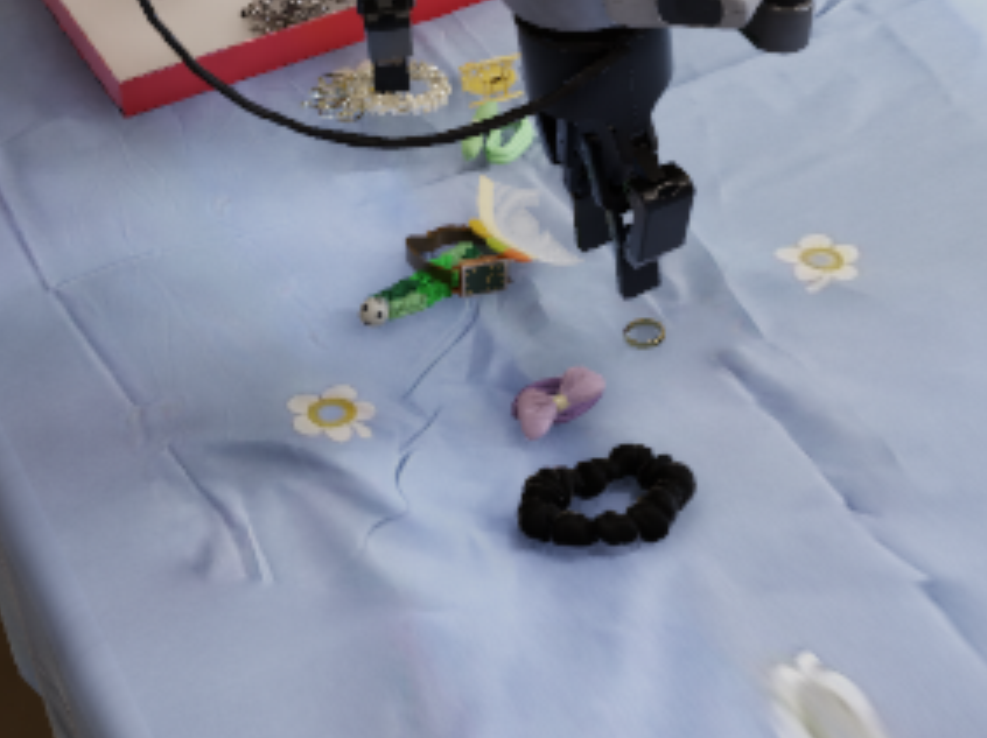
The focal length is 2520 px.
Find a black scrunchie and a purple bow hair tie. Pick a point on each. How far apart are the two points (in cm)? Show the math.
Black scrunchie: at (558, 484), depth ≈ 129.1 cm
Purple bow hair tie: at (547, 407), depth ≈ 134.5 cm
Offset in the image plane ≈ 3.9 cm
Depth offset = 134.5 - 129.1 = 5.4 cm
Straight-line distance = √(offset in the image plane² + depth offset²) = √(3.9² + 5.4²) = 6.7 cm
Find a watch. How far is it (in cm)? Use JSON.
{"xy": [488, 267], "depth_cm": 144.2}
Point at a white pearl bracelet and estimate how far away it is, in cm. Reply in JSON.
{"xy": [372, 99], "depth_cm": 154.4}
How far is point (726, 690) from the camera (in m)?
1.198
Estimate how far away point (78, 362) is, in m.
1.434
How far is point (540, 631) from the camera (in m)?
1.241
